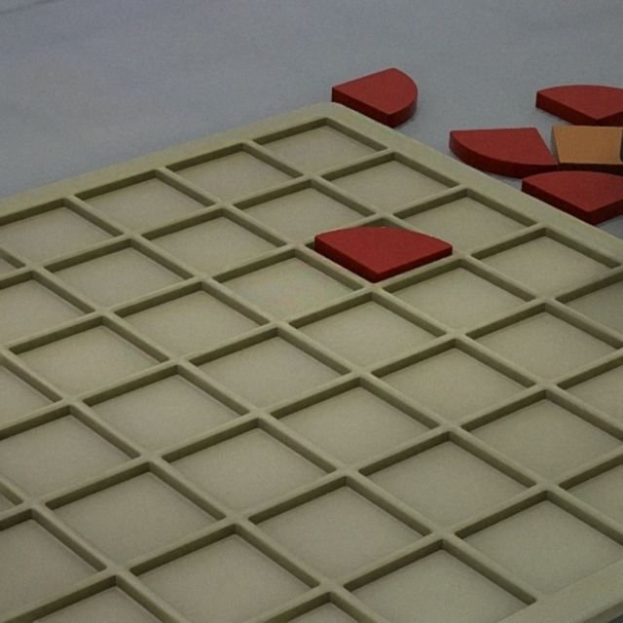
| the point at column 600, row 127 depth value (m) | 0.610 |
| depth at the red quarter circle tile seen at column 491, row 150 (m) | 0.595 |
| farther from camera (the point at column 7, row 410 vs the point at column 319, row 121) | point at column 319, row 121 |
| measured depth of the point at column 167, row 365 (m) | 0.489 |
| the point at column 416, row 224 vs the point at column 295, row 441 farther | point at column 416, row 224 |
| the point at column 244, row 163 observed depth (m) | 0.589 |
